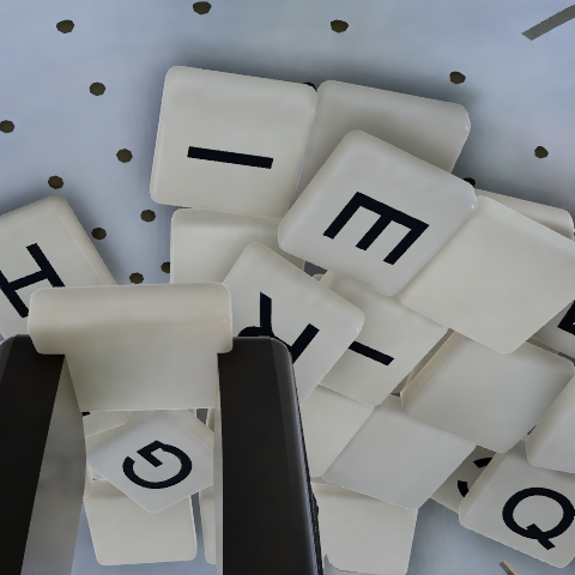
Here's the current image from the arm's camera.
Q: Check whether the end effector's approach axis comes within 4.6 centimeters of the tile at pixel (526, 524).
1. Yes
2. No
A: 2.
Q: Please estimate how far the tile at pixel (526, 524) lies ahead of the gripper tips along its pointing axis.
1. 1.0 centimeters
2. 4.6 centimeters
3. 2.2 centimeters
4. 9.7 centimeters
A: 3.
